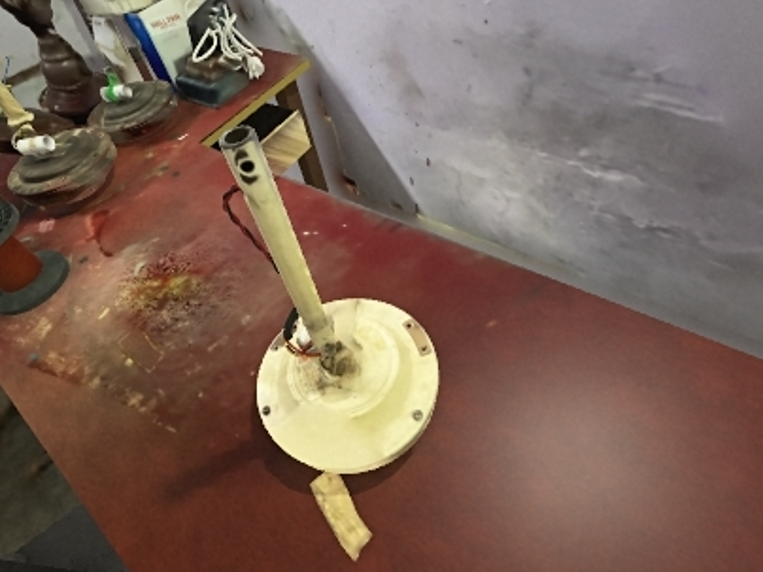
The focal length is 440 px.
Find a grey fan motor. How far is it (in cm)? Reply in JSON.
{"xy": [123, 108], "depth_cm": 100.2}
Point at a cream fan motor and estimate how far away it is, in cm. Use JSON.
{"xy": [382, 408], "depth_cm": 45.5}
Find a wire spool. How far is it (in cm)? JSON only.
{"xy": [8, 267], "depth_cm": 71.9}
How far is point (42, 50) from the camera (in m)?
1.028
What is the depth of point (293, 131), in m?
1.163
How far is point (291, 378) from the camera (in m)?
0.491
